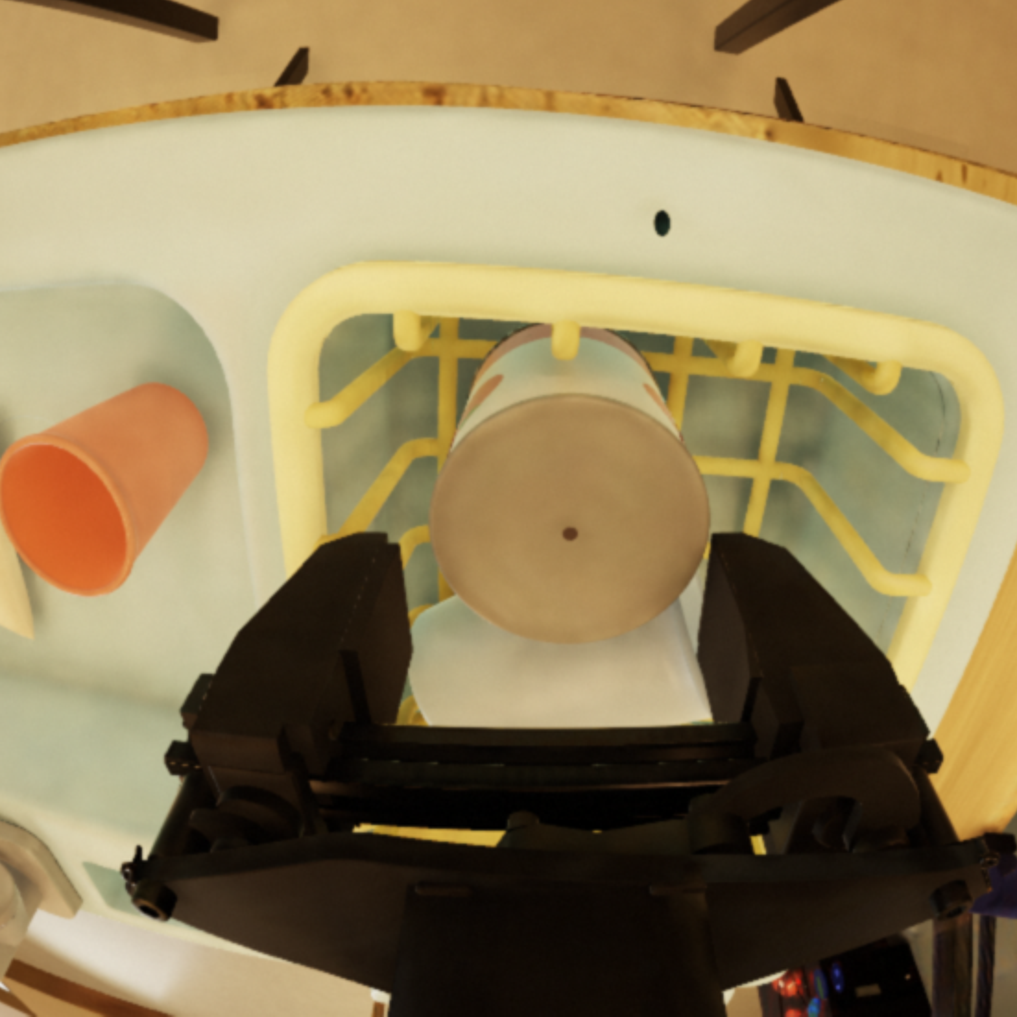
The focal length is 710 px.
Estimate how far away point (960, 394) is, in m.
0.114
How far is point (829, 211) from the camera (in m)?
0.104
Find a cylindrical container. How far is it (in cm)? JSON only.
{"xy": [574, 504], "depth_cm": 11.1}
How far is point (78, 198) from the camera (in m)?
0.101
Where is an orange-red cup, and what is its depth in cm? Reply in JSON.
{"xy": [120, 458], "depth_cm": 13.7}
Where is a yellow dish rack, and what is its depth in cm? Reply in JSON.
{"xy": [484, 292], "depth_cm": 10.4}
